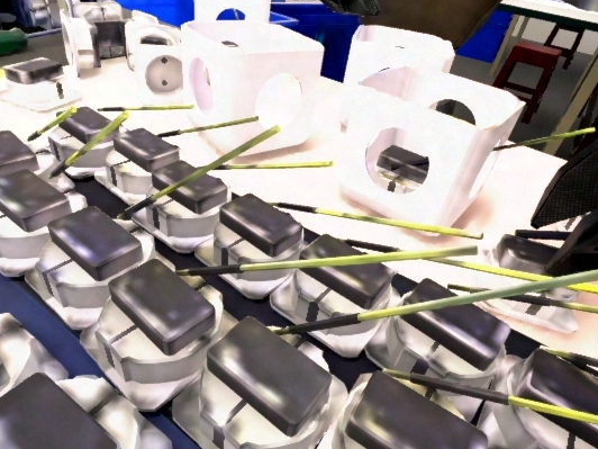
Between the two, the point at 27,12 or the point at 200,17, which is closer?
the point at 200,17

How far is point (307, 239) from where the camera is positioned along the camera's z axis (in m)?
0.23

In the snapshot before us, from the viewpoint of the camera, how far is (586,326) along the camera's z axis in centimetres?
20.5

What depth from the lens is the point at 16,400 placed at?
0.11 metres

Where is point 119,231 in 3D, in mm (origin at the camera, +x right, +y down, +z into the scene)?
(-77, 3, 168)

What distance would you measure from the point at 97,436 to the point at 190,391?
4.0 cm

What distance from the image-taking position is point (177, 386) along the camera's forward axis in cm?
13.9

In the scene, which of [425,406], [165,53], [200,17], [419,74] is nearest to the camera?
[425,406]

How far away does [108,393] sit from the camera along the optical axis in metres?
0.12

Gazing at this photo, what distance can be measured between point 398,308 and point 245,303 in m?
0.09

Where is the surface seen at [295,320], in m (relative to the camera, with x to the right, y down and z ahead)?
(-0.002, 0.042, 0.172)

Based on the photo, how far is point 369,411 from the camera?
0.12m

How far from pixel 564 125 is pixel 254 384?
186.2 centimetres

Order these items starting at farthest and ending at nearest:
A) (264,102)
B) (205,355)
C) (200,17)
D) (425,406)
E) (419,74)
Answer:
(200,17), (264,102), (419,74), (205,355), (425,406)

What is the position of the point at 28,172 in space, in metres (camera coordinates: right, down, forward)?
(-0.134, -0.025, 0.193)

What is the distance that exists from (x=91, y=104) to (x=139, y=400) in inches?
11.36

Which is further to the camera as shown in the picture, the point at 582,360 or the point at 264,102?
the point at 264,102

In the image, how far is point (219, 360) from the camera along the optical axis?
125mm

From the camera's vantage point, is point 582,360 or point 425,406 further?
point 582,360

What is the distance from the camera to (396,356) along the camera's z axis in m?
0.16

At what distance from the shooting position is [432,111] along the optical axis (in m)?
0.20

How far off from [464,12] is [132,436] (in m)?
0.48

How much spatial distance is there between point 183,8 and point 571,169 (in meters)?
1.33
